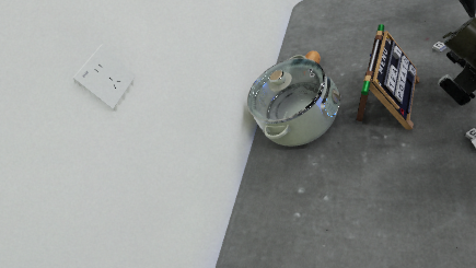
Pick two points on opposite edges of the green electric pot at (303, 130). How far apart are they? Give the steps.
Actual size ≈ 22.5 cm
Opposite edges: (268, 137), (340, 94)
Size in the image = √((340 - 268)² + (137 - 94)²) = 84 px
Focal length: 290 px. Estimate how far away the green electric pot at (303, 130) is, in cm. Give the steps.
Depth = focal length × actual size / size in the image = 290 × 22.5 / 84 = 77.7 cm
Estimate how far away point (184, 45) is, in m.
0.730
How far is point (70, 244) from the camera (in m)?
0.460
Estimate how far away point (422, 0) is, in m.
0.991
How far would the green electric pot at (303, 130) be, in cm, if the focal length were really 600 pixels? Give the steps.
Depth = focal length × actual size / size in the image = 600 × 22.5 / 84 = 160.7 cm
